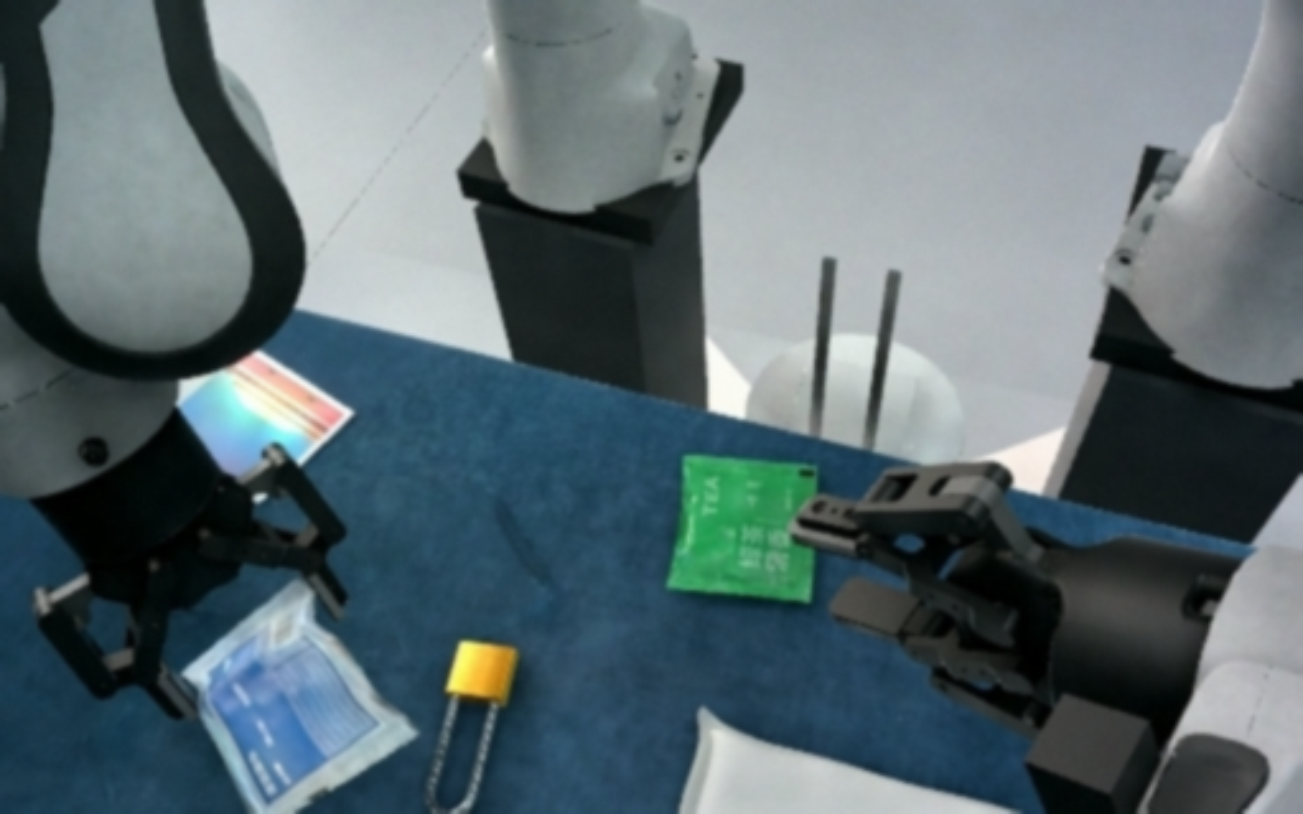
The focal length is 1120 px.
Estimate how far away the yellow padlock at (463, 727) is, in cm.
65.0
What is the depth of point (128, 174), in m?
0.352
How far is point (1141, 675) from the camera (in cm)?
33.9
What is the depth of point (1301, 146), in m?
0.608
